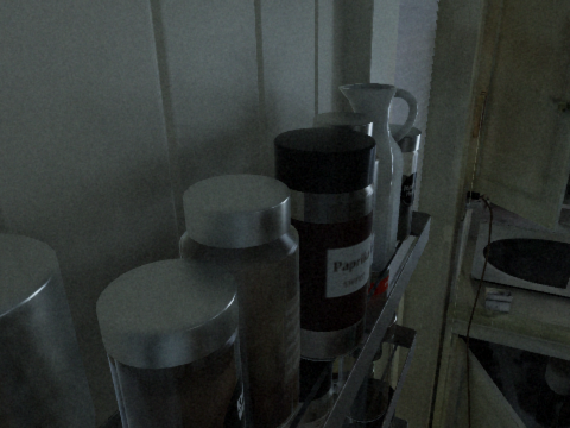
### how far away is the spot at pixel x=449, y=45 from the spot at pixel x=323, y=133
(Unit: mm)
1117 millimeters.

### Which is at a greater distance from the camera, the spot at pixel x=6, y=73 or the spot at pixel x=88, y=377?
The spot at pixel x=88, y=377.

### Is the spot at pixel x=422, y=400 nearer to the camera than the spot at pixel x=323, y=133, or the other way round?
The spot at pixel x=323, y=133.

